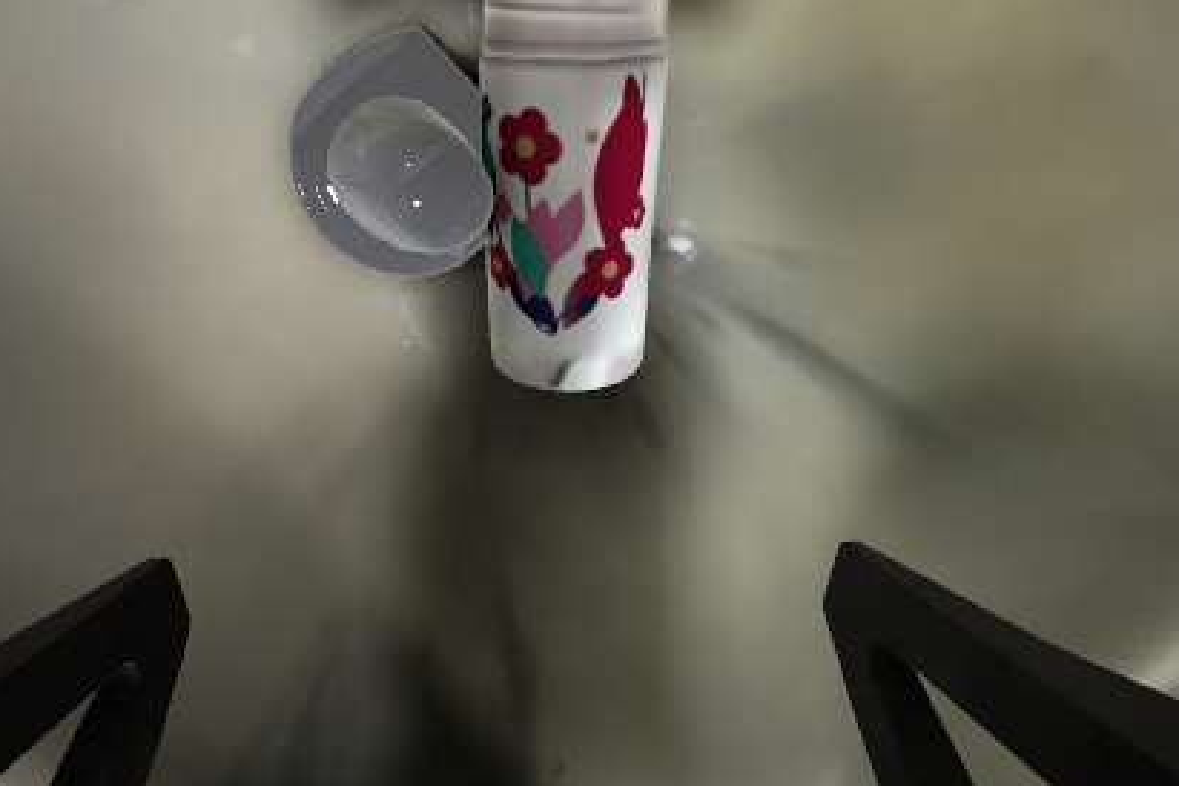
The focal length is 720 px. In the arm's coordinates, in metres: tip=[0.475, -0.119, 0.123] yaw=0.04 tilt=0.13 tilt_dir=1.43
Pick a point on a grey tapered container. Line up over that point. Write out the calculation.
Grey tapered container: at (357, 164)
Where the gripper would land: (497, 277)
Offset right in the picture ≈ -0.051 m
Offset up in the picture ≈ 0.045 m
Picture right, in the arm's axes = (cos(yaw), sin(yaw)) = (cos(0.04), sin(0.04)) = (0.999, 0.040)
Picture up, in the arm's axes = (-sin(yaw), cos(yaw)) = (-0.040, 0.999)
Move = offset right × picture right + offset up × picture up = -0.051 × (0.999, 0.040) + 0.045 × (-0.040, 0.999) = (-0.053, 0.043) m
Goal = tip + move = (0.475, -0.119) + (-0.053, 0.043) = (0.422, -0.076) m
Length of the move = √((-0.053)² + 0.043²) = 0.068 m
Lined up to begin with (within 0.02 m)? 0.068 ≥ 0.02, so no
